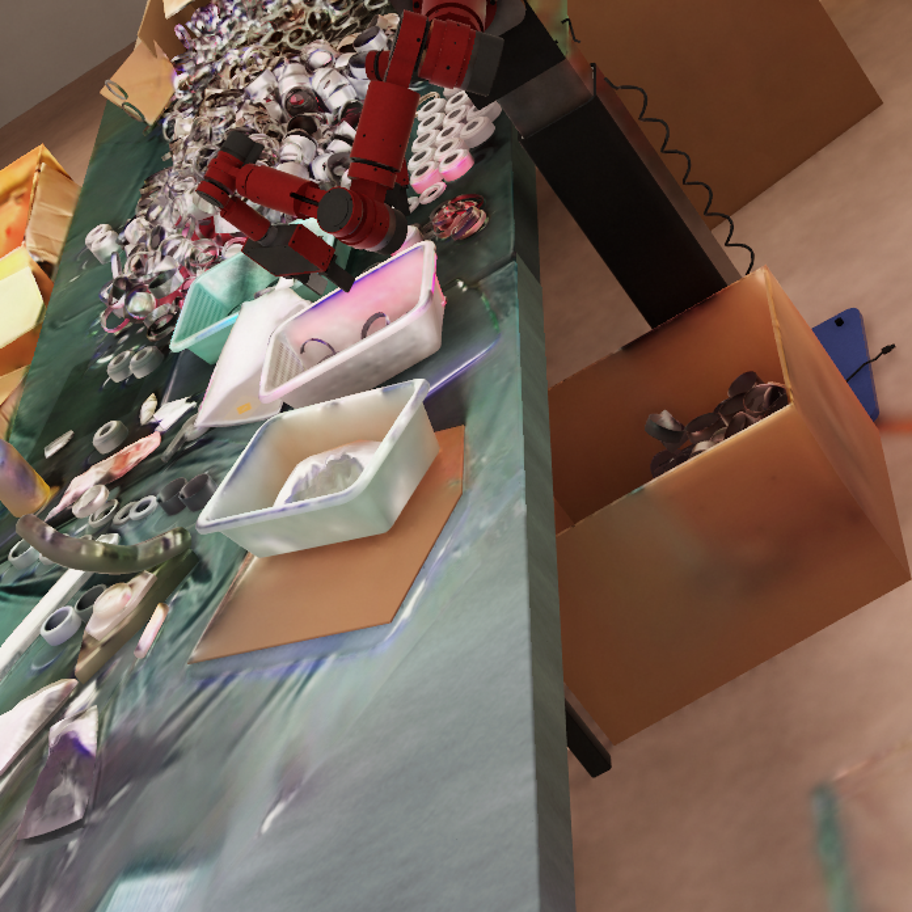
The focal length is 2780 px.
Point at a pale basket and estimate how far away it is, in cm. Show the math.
Location: (253, 510)
Opposite edges: (207, 504), (438, 446)
Apparent size = √((438 − 207)² + (504 − 446)²) = 238 px
Real size ≈ 39.6 cm
Depth = focal length × real size / apparent size = 2780 × 39.6 / 238 = 462.6 cm
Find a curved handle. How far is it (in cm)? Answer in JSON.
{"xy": [156, 578], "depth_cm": 459.8}
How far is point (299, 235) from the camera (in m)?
4.607
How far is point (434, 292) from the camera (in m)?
4.763
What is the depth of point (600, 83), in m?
4.971
